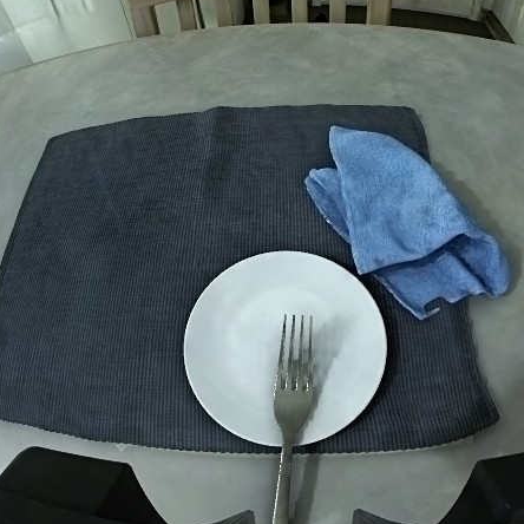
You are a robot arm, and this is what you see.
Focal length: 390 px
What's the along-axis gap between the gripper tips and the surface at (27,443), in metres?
0.088m
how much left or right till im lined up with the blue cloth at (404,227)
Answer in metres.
right 0.074m
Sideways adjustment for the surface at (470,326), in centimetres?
right 12.7cm
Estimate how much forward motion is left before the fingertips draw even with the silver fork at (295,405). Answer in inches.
4.1in
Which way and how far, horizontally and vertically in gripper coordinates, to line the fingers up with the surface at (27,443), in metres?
left 0.218m, down 0.063m
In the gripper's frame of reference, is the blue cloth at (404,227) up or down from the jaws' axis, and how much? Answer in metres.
up 0.091m
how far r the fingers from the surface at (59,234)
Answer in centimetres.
32.5cm
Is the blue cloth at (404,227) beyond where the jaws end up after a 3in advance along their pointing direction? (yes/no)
yes
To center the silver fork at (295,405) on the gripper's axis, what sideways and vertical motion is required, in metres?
left 0.005m, down 0.014m
